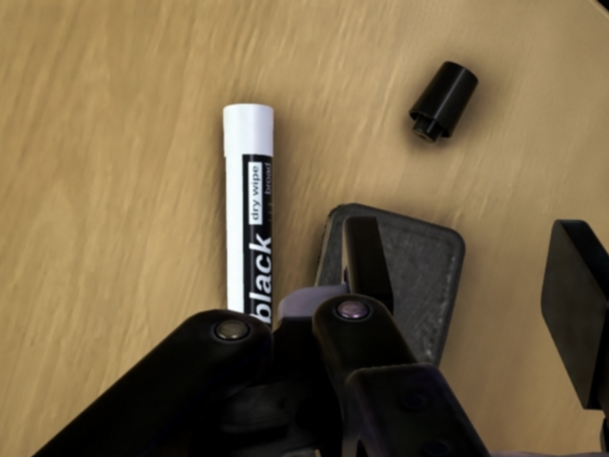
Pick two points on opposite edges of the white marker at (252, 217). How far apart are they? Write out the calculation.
Physical span ≈ 1.7 cm
Endpoints: (225, 217), (273, 217)
Span in the image = 273 − 225 = 48 px
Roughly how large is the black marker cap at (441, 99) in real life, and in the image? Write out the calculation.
Physical span ≈ 3.0 cm
Endpoints: (422, 139), (459, 65)
Span in the image = √((459 − 422)² + (139 − 65)²) = 83 px
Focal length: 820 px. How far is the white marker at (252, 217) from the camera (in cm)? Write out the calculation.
Depth = focal length × physical span ÷ span in the image = 820 × 1.7 ÷ 48 = 29.0 cm
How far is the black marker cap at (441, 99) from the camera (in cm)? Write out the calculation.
Depth = focal length × physical span ÷ span in the image = 820 × 3.0 ÷ 83 = 29.6 cm
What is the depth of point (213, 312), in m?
0.123
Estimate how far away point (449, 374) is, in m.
0.307
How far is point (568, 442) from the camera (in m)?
0.307
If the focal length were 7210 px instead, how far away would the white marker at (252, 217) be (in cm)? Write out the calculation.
Depth = focal length × physical span ÷ span in the image = 7210 × 1.7 ÷ 48 = 255.4 cm
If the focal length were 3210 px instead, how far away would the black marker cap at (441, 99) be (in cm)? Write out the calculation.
Depth = focal length × physical span ÷ span in the image = 3210 × 3.0 ÷ 83 = 116.0 cm
